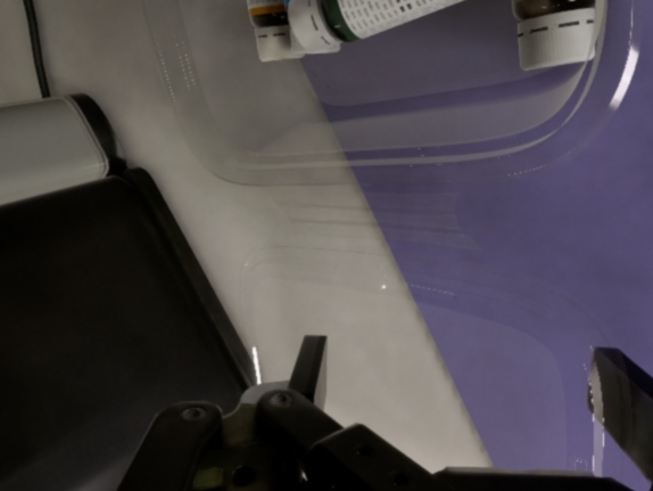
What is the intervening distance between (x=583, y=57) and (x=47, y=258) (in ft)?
1.124

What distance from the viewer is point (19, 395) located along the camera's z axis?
1.009 ft

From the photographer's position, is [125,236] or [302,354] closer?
[302,354]

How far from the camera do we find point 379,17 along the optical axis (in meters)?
0.157

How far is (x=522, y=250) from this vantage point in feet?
0.613

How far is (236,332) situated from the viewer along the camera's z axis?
384 millimetres

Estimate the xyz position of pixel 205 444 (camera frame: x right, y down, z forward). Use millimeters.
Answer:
(-24, 40, 99)

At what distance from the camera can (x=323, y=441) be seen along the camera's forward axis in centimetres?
9.0

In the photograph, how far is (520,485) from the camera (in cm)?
8.6

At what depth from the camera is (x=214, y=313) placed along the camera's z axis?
0.378 m

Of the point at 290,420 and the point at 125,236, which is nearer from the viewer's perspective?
the point at 290,420

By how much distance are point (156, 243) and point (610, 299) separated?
0.322 m

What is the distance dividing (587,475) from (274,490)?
66 mm

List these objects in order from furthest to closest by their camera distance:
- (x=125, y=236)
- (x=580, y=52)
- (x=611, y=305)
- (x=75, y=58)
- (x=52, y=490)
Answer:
(x=75, y=58)
(x=125, y=236)
(x=52, y=490)
(x=611, y=305)
(x=580, y=52)

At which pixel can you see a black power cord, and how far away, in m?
[32,23], 0.423 m

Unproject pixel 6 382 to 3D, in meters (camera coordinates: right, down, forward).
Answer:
(-0.194, 0.083, 0.306)

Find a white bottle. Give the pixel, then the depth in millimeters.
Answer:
(371, 7), 155 millimeters

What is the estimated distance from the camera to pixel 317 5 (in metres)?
0.164

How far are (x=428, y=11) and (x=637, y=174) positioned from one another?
0.290 feet
